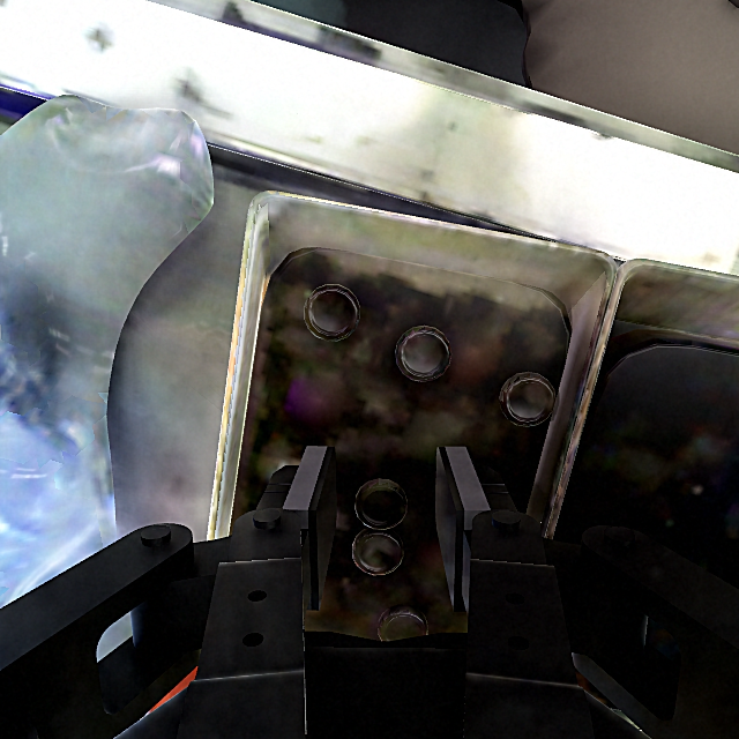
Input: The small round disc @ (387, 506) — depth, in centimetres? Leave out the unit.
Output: 16.9
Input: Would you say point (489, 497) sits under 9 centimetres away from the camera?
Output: no
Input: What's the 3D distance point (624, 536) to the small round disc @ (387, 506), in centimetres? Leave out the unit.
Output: 7.3
